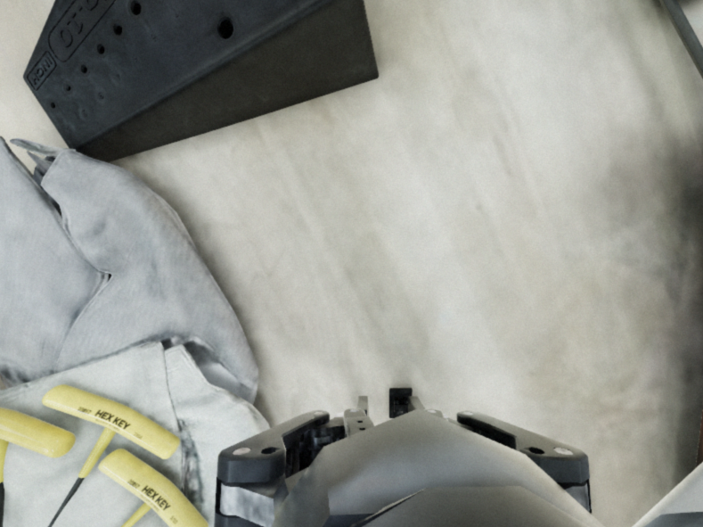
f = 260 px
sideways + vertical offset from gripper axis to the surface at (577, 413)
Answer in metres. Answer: 0.142 meters to the right / 0.003 meters down
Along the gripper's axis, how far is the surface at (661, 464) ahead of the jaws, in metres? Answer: around 0.016 meters
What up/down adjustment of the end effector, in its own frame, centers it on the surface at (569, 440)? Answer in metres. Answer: 0.025 meters down
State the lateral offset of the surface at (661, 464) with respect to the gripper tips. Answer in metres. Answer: 0.208 meters to the right
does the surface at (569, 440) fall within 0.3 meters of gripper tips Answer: yes
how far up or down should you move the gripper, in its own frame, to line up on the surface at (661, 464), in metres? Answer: 0.043 meters down
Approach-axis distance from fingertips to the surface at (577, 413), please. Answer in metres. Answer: around 0.008 meters
